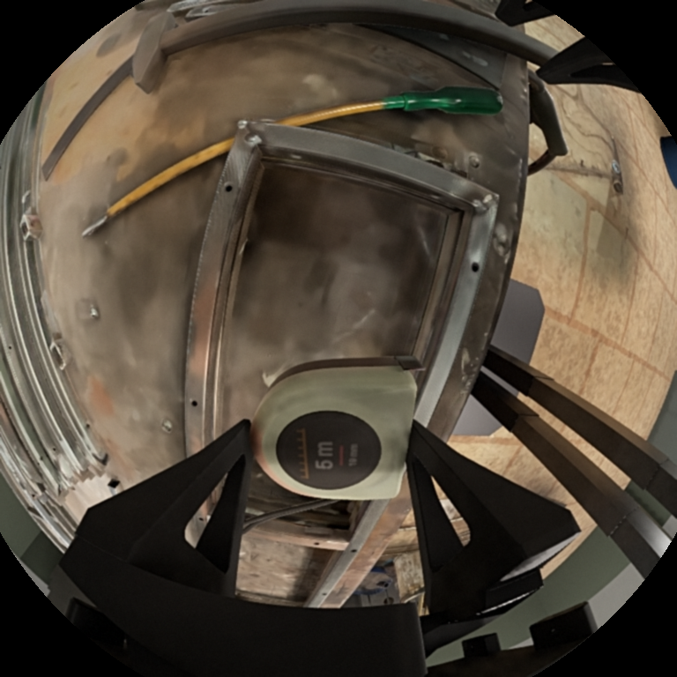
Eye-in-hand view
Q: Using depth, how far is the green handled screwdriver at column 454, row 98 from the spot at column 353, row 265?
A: 146 mm.
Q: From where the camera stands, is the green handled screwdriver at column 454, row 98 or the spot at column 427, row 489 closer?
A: The spot at column 427, row 489.
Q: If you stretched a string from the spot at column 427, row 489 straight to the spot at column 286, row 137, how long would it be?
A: 179 mm.
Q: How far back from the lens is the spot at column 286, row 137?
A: 115 mm.
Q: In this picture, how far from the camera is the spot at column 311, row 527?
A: 202 mm.
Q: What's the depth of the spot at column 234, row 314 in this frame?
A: 175 mm.
